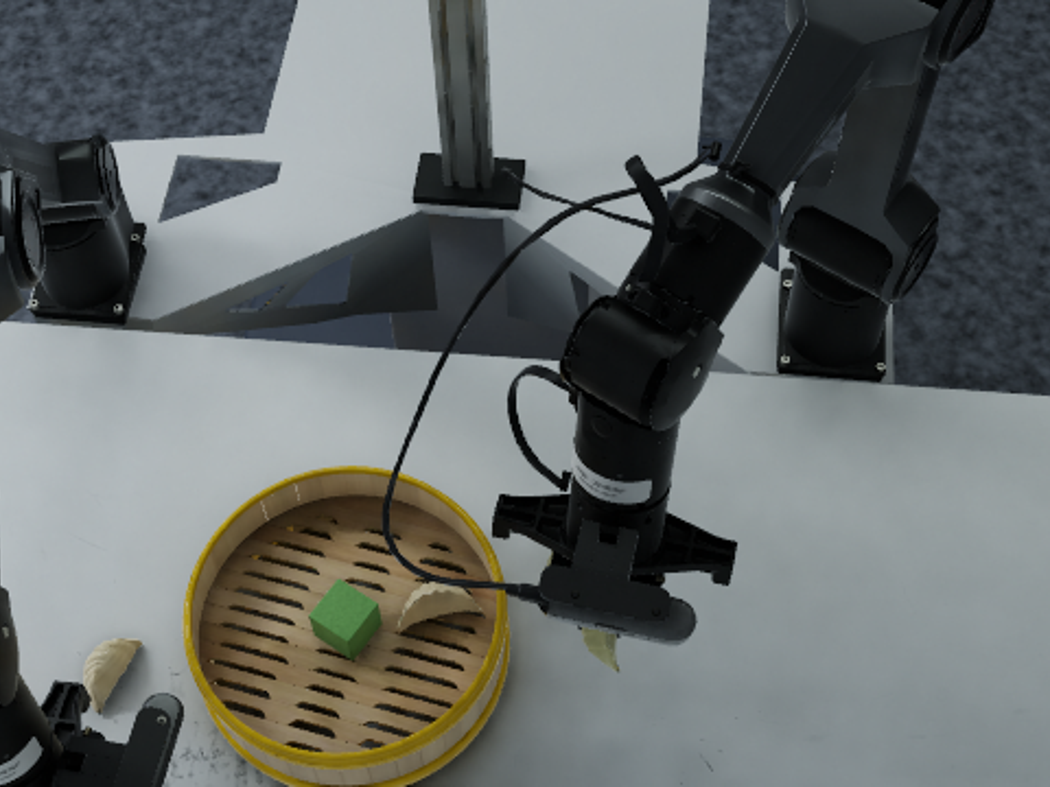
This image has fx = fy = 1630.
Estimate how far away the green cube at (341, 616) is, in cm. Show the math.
Physical span ≈ 4.2 cm
Endpoints: (321, 600), (369, 638)
Span in pixels = sqrt((369 - 321)^2 + (638 - 600)^2) = 61 px
Depth = focal length * physical span / span in pixels = 1630 * 4.2 / 61 = 112.2 cm
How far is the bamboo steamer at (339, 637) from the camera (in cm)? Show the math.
Physical span ≈ 22.9 cm
Endpoints: (227, 517), (452, 759)
Span in pixels = sqrt((452 - 227)^2 + (759 - 517)^2) = 330 px
Depth = focal length * physical span / span in pixels = 1630 * 22.9 / 330 = 113.1 cm
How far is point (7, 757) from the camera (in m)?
0.882
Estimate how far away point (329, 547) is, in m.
1.155
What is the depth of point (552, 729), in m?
1.097
